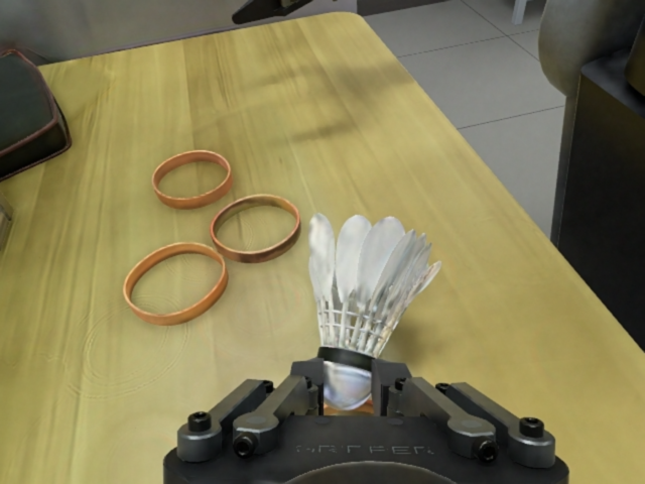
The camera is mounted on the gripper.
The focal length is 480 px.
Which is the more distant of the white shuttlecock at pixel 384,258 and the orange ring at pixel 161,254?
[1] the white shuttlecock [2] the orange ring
2
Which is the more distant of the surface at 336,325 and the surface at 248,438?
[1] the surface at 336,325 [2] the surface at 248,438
1
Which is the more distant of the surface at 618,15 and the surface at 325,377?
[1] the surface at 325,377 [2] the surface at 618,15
2
